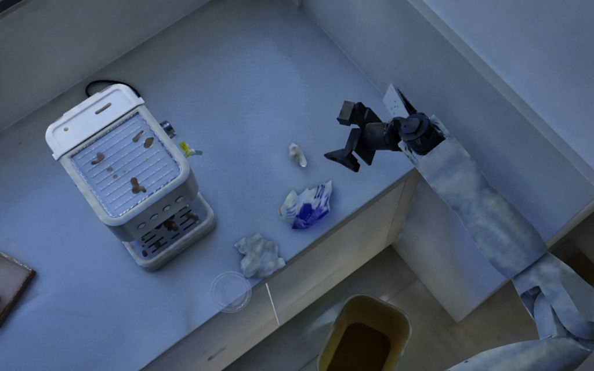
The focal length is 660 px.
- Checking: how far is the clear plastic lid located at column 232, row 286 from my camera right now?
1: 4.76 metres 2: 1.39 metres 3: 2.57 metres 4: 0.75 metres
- 2
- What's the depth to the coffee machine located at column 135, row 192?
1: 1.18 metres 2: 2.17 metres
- 1
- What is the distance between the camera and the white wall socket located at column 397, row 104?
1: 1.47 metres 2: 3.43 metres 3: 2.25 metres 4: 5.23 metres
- 1
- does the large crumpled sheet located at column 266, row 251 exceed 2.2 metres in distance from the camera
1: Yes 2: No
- 2
